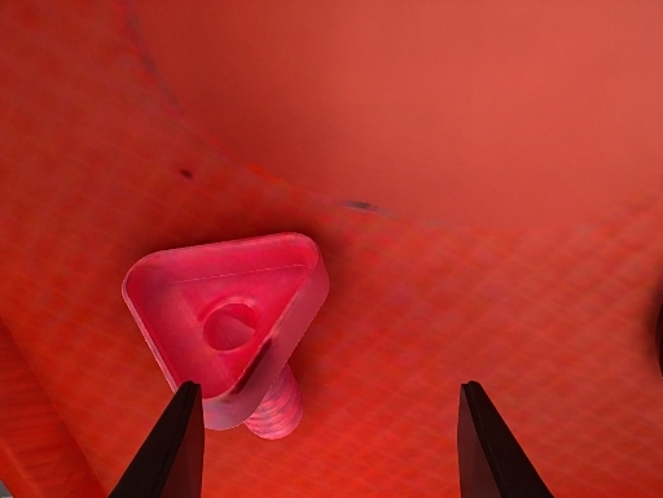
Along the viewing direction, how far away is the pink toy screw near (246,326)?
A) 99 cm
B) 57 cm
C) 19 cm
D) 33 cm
C)
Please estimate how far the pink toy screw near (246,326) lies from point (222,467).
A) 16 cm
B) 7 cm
B)
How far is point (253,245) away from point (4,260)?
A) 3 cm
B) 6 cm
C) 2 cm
B)
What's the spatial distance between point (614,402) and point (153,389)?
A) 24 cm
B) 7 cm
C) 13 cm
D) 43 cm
C)
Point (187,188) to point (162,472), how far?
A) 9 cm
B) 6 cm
A)
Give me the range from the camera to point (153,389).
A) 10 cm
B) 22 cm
B)
